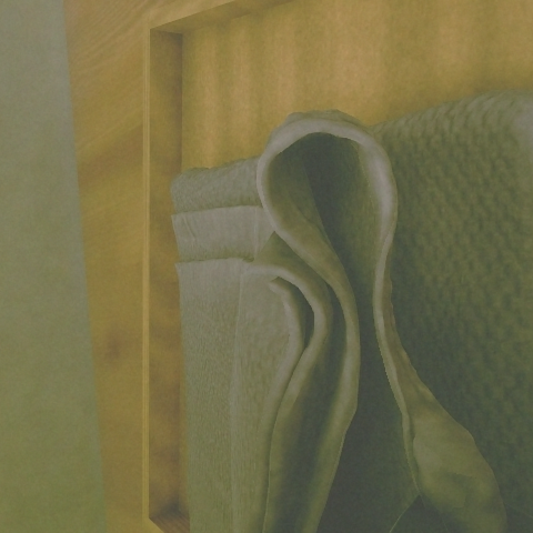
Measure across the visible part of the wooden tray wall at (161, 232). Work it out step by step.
True size ≈ 24.4 cm
Opposite edges: (160, 515), (163, 31)
Apparent size = √((163 − 160)² + (515 − 31)²) = 484 px
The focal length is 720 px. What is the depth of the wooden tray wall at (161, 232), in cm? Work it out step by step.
Distance = focal length × true size / apparent size = 720 × 24.4 / 484 = 36.3 cm
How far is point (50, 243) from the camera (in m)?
0.531
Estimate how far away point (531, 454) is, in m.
0.175
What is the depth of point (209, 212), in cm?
25.4
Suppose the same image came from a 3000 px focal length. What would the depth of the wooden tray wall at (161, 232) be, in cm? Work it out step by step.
Distance = focal length × true size / apparent size = 3000 × 24.4 / 484 = 151.2 cm
